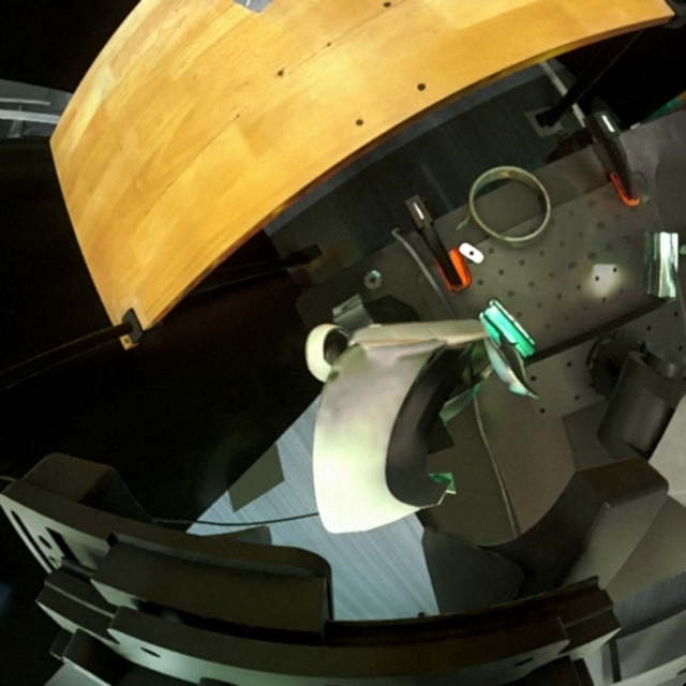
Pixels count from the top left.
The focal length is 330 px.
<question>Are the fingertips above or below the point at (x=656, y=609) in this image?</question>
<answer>above</answer>
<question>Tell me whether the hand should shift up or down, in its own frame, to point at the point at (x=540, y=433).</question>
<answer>down</answer>
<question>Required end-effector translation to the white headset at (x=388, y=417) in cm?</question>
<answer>right by 2.4 centimeters / up by 2.9 centimeters / forward by 6.5 centimeters</answer>
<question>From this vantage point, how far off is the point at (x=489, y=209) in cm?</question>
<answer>31.5 centimeters</answer>
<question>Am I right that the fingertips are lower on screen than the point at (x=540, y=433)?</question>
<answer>yes</answer>
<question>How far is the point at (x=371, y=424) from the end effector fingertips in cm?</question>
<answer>6.7 centimeters</answer>
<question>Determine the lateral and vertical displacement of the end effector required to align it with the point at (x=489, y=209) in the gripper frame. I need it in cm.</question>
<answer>right by 15.1 centimeters / up by 17.0 centimeters</answer>
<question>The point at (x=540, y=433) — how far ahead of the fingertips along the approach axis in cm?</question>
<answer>20.6 centimeters</answer>
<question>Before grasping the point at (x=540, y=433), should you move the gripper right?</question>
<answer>yes</answer>
